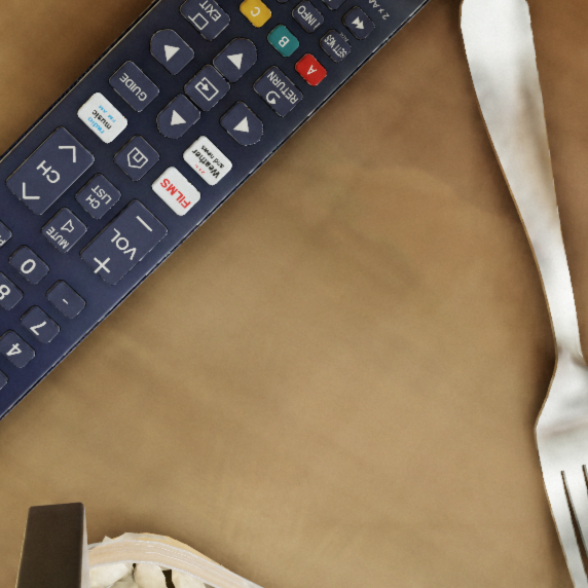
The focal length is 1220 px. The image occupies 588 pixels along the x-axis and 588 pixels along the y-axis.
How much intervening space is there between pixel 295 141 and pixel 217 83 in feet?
0.117

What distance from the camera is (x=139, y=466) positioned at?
32.1cm

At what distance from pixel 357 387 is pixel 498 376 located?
0.037 m

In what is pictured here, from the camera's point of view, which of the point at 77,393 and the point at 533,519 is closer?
the point at 77,393

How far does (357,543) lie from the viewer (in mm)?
335

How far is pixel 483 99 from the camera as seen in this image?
11.99 inches

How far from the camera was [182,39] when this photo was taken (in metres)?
0.273

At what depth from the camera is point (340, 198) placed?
0.309 metres

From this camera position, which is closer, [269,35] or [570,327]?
[269,35]

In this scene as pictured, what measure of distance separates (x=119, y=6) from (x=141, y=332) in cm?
8.2

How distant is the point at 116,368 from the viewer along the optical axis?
31.4cm

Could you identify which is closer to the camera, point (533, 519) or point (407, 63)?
point (407, 63)

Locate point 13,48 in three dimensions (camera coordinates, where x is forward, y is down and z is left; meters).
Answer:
(0.290, -0.059, 0.067)

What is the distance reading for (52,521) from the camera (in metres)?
0.149

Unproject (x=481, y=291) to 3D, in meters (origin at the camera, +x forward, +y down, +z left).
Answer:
(0.320, -0.001, -0.048)

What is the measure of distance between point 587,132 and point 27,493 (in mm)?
172

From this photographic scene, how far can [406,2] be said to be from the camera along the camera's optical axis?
0.277 metres

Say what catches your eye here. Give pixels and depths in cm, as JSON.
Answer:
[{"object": "remote control", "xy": [295, 43], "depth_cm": 27.4}, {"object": "metal utensil", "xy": [586, 428], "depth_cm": 33.1}]
